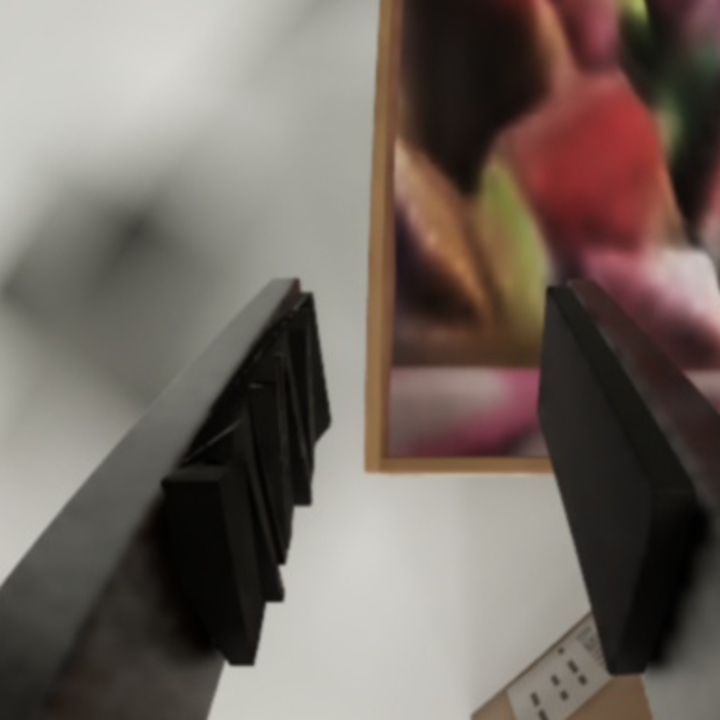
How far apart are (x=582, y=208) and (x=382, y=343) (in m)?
0.060

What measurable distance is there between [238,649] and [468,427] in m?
0.083

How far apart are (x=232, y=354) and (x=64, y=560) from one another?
0.030m

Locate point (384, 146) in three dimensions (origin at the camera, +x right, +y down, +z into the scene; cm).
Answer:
(0.4, -4.1, 12.0)

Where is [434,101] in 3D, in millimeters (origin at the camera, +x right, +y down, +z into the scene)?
(18, -65, 154)

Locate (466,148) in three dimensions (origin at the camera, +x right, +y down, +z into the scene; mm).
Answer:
(25, -51, 150)

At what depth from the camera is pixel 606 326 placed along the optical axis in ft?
0.211

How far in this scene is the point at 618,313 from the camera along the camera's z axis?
6.8cm

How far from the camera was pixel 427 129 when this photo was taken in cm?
15.0

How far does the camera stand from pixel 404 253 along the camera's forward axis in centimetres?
14.1

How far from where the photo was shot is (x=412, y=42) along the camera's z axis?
6.16 inches

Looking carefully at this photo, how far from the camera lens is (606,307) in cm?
7.0

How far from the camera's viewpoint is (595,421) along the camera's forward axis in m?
0.055

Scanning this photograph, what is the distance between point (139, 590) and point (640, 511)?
1.32 inches

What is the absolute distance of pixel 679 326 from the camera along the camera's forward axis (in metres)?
0.128

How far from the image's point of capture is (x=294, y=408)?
0.225ft

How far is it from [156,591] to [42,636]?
0.011 m

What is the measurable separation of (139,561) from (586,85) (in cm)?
14.5
